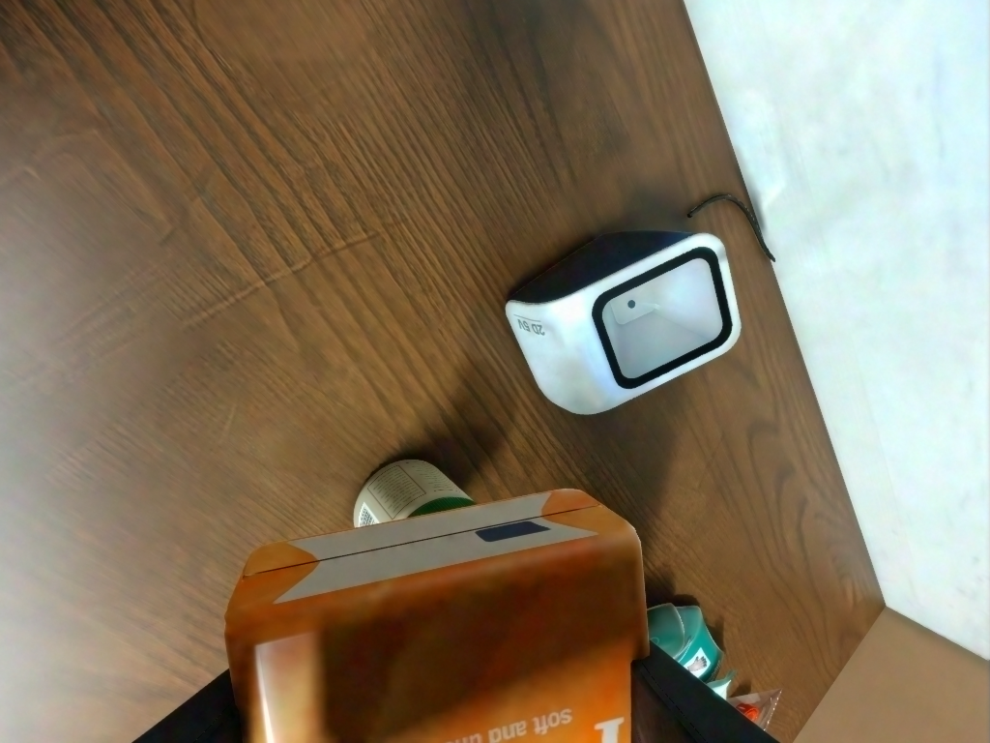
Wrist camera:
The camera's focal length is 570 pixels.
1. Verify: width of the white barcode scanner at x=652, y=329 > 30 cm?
no
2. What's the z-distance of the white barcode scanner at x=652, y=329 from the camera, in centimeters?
38.9 cm
